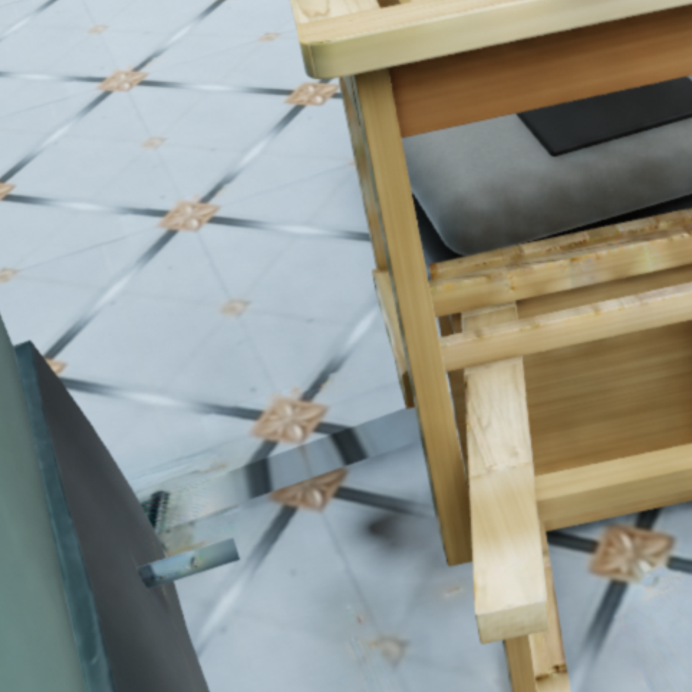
Find the depth of the tall stool located at (557,435). Roughly is fine. Tell me briefly.

About 1.4m from the camera.

Which is farther away in this picture, the grey pipe stub located at (177,567) or pixel (414,336)? Tell me briefly.

the grey pipe stub located at (177,567)

Check which of pixel (9,286) and pixel (620,25) is farther from the camera. Answer in a sentence.

Pixel (9,286) is further.

Estimate the distance from the camera to pixel (573,448). Roughly is fine. Tell me briefly.

About 1.4m.

